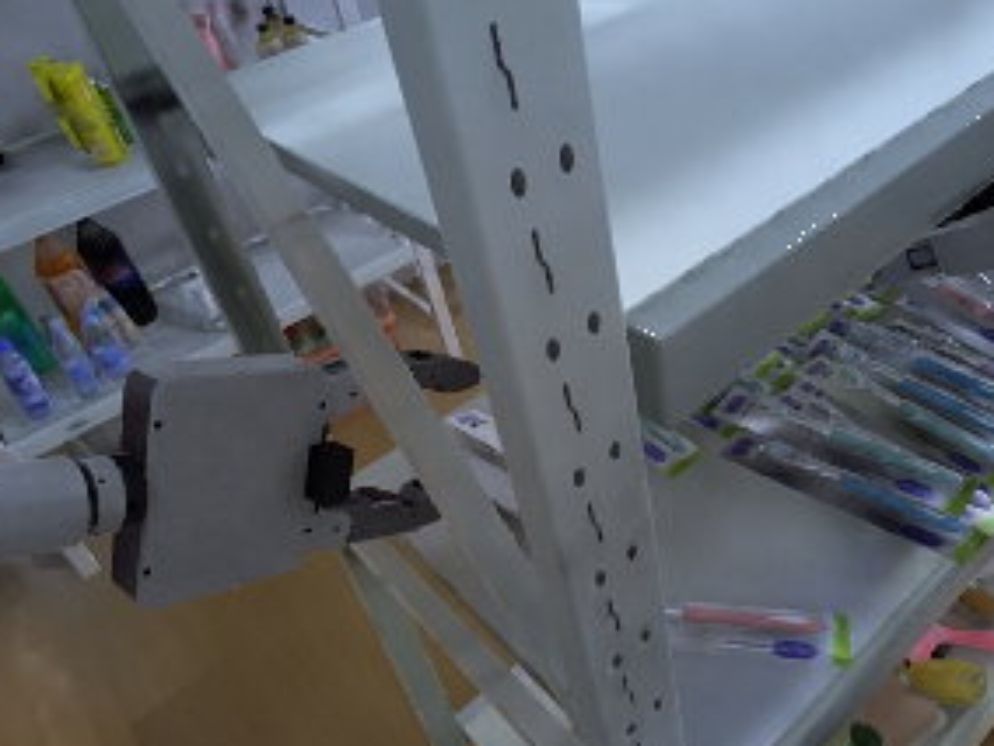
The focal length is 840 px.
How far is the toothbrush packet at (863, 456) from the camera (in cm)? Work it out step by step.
Actual size ≈ 24.2 cm
Edges: (721, 400), (969, 499)
Size in the image = √((969 - 721)² + (499 - 400)²) = 267 px
Distance = focal length × actual size / size in the image = 840 × 24.2 / 267 = 76.1 cm
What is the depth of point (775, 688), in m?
0.63
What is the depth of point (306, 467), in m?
0.60
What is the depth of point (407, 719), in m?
1.73
